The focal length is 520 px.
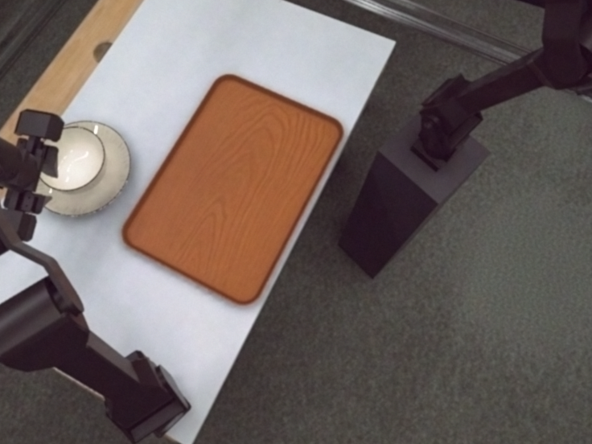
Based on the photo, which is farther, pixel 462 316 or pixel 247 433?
pixel 462 316

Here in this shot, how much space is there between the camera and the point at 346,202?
1.600m

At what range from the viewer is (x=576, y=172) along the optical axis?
5.454 feet

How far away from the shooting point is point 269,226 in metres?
0.888

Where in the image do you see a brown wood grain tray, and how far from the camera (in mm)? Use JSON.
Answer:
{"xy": [222, 168], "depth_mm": 917}

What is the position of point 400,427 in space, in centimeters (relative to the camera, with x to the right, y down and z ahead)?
(26.6, 52.9, 141.1)

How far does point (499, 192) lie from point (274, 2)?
94.9 centimetres

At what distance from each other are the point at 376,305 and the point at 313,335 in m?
0.198

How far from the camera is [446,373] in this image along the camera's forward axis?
1.459 metres

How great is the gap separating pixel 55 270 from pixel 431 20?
164.4 centimetres

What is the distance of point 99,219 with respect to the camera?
88.4 cm

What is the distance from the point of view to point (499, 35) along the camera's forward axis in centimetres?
181.3

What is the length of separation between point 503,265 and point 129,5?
3.969 ft

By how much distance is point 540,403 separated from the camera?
4.751 feet

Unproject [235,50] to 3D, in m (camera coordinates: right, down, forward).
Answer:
(-0.118, -0.333, 0.998)

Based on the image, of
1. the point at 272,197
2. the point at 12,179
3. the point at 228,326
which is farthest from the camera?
the point at 272,197

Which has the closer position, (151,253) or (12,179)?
(12,179)

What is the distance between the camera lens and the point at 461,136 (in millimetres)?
847
